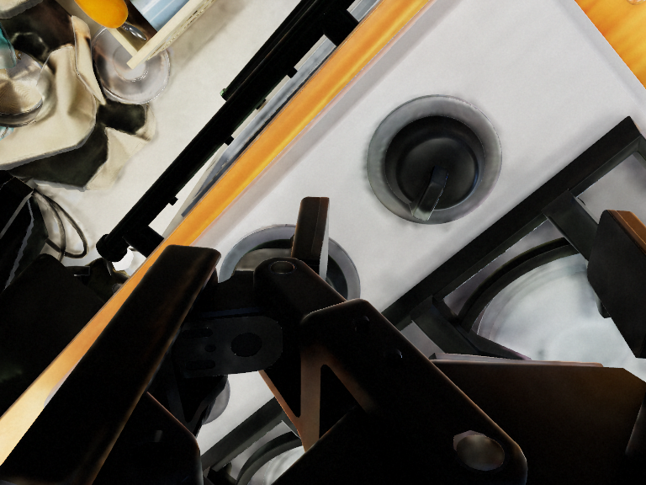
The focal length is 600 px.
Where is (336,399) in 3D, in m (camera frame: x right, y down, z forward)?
(0.002, 0.027, 0.104)

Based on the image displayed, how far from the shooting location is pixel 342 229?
0.786 ft

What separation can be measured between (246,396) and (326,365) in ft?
0.642

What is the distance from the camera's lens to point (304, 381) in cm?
10.7

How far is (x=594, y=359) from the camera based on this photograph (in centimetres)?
24.9

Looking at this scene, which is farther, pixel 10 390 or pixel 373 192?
pixel 10 390

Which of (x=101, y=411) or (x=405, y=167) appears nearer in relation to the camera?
(x=101, y=411)

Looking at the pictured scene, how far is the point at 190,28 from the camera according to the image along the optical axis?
2.506 ft

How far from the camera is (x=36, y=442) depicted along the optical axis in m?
0.076

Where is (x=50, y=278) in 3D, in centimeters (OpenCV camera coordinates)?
(-34.8, 4.6, 76.5)

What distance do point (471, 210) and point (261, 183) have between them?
82mm

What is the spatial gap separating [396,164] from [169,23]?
500 millimetres

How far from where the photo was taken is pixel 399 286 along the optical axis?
250 millimetres

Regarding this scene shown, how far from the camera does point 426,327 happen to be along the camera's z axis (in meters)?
0.233

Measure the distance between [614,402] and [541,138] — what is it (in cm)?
14.4

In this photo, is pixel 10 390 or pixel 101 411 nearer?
pixel 101 411

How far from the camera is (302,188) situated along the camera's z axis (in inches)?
9.17
